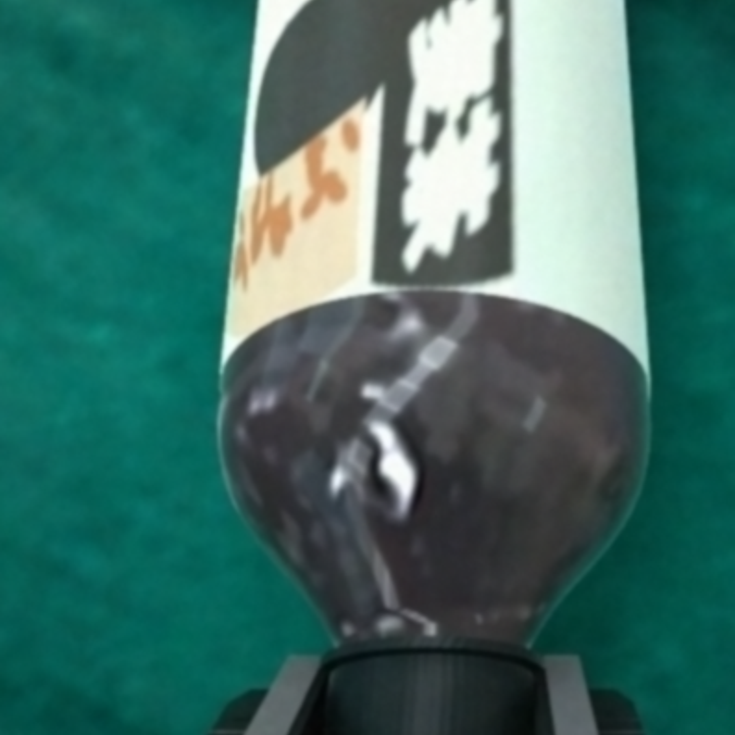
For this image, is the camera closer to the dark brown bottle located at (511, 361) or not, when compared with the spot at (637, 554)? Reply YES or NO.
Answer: YES
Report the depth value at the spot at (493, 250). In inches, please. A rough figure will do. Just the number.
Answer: 6
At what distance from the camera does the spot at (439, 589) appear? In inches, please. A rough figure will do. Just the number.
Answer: 6
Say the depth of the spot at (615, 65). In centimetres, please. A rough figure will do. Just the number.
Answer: 18
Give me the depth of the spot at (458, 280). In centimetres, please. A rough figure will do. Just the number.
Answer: 15
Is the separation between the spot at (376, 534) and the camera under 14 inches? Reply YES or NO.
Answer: YES
